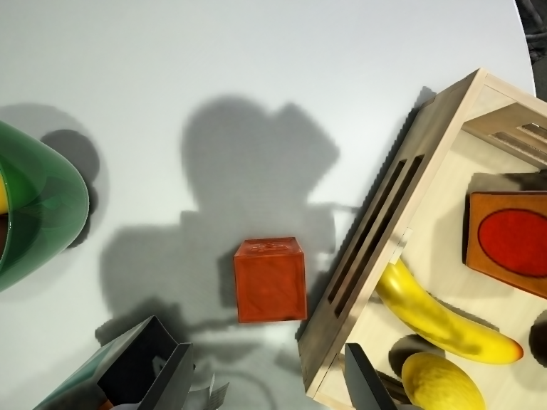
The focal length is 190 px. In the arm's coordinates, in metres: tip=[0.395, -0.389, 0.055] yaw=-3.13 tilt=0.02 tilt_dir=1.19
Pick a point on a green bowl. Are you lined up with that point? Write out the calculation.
Green bowl: pixel (40, 235)
Where the gripper would land: (271, 303)
Error right in the image: about -0.160 m
Error up in the image: about 0.057 m
Image right, in the arm's axes = (cos(yaw), sin(yaw)) = (cos(-3.13), sin(-3.13)) = (-1.000, -0.012)
Image up, in the arm's axes = (-sin(yaw), cos(yaw)) = (0.012, -1.000)
Move = error right * image right + error up * image up = -0.160 * (-1.000, -0.012) + 0.057 * (0.012, -1.000) = (0.161, -0.055) m
Goal = tip + move = (0.395, -0.389) + (0.161, -0.055) = (0.556, -0.444) m
Distance to move = sqrt(0.161^2 + (-0.055)^2) = 0.170 m
Lined up (within 0.02 m)? 0.170 >= 0.02, so no
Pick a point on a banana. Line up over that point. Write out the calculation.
Banana: pixel (394, 284)
Where the gripper would land: (271, 303)
Error right in the image: about 0.105 m
Error up in the image: about 0.010 m
Image right, in the arm's axes = (cos(yaw), sin(yaw)) = (cos(-3.13), sin(-3.13)) = (-1.000, -0.012)
Image up, in the arm's axes = (-sin(yaw), cos(yaw)) = (0.012, -1.000)
Move = error right * image right + error up * image up = 0.105 * (-1.000, -0.012) + 0.010 * (0.012, -1.000) = (-0.105, -0.011) m
Goal = tip + move = (0.395, -0.389) + (-0.105, -0.011) = (0.290, -0.400) m
Distance to move = sqrt((-0.105)^2 + (-0.011)^2) = 0.106 m
Lined up before moving (within 0.02 m)? 0.106 >= 0.02, so no
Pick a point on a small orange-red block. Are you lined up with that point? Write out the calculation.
Small orange-red block: pixel (260, 280)
Where the gripper would land: (271, 303)
Error right in the image: about -0.008 m
Error up in the image: about 0.019 m
Image right, in the arm's axes = (cos(yaw), sin(yaw)) = (cos(-3.13), sin(-3.13)) = (-1.000, -0.012)
Image up, in the arm's axes = (-sin(yaw), cos(yaw)) = (0.012, -1.000)
Move = error right * image right + error up * image up = -0.008 * (-1.000, -0.012) + 0.019 * (0.012, -1.000) = (0.008, -0.019) m
Goal = tip + move = (0.395, -0.389) + (0.008, -0.019) = (0.403, -0.408) m
Distance to move = sqrt(0.008^2 + (-0.019)^2) = 0.021 m
Lined up (within 0.02 m)? 0.021 >= 0.02, so no
